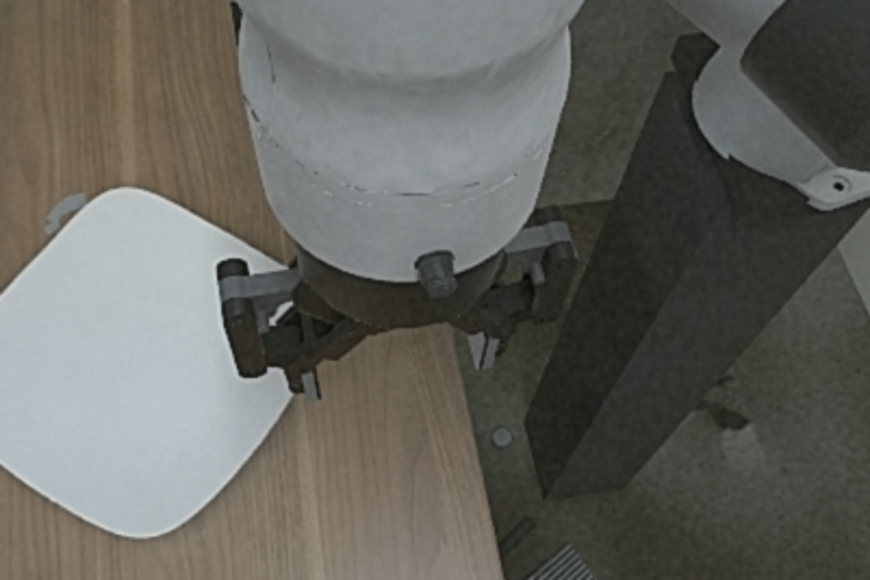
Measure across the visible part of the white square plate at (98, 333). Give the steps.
Real size: about 21.0 cm
Edge pixels: (32, 487), (232, 236)
Size in the image = sqrt((232 - 32)^2 + (487 - 236)^2) = 321 px
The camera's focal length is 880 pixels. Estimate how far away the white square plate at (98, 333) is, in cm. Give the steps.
Depth = focal length * real size / size in the image = 880 * 21.0 / 321 = 57.6 cm
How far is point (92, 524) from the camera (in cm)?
55.3
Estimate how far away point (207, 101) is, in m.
0.708
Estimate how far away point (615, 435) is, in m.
1.179
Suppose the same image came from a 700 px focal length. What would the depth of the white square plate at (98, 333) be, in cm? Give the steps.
Depth = focal length * real size / size in the image = 700 * 21.0 / 321 = 45.8 cm
